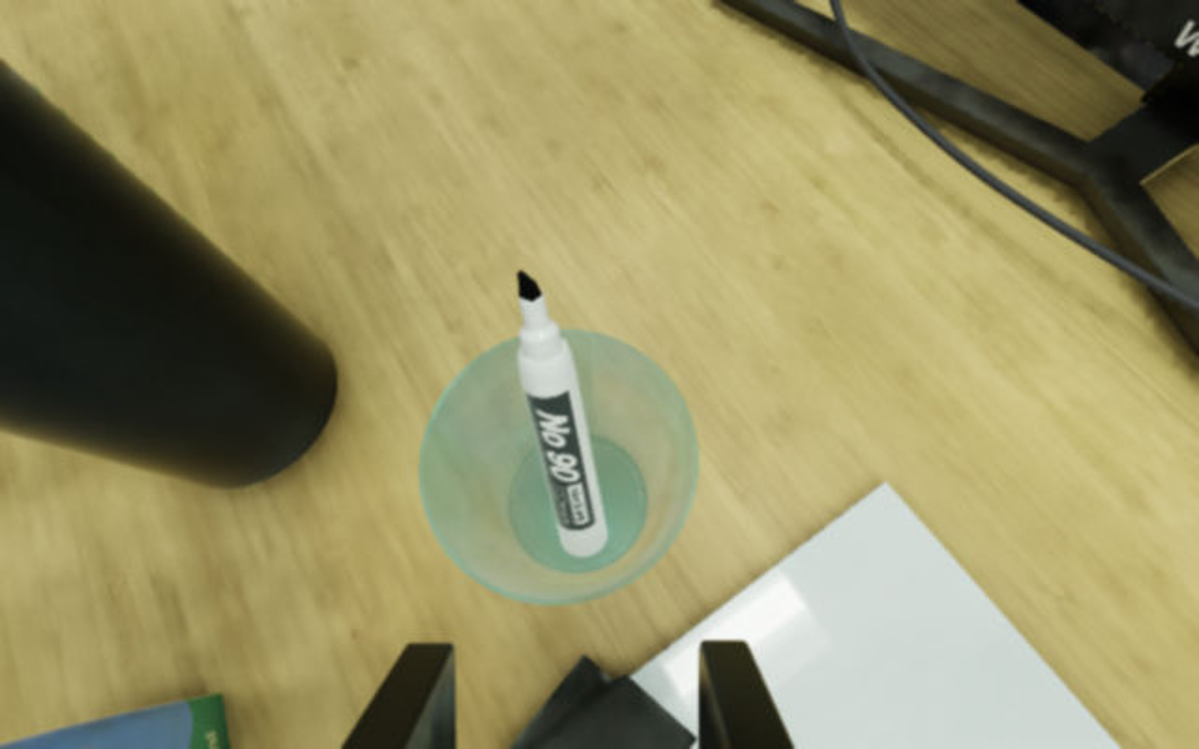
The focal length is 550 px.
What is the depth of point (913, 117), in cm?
27.2
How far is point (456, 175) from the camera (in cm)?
29.8
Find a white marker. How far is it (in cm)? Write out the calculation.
Pixel: (566, 425)
Opposite edges: (522, 390), (576, 377)
Apparent span = √((576 − 522)² + (390 − 377)²) = 56 px
Real span ≈ 1.6 cm
Depth = focal length × real span / apparent span = 550 × 1.6 / 56 = 15.7 cm
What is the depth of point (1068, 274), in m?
0.262
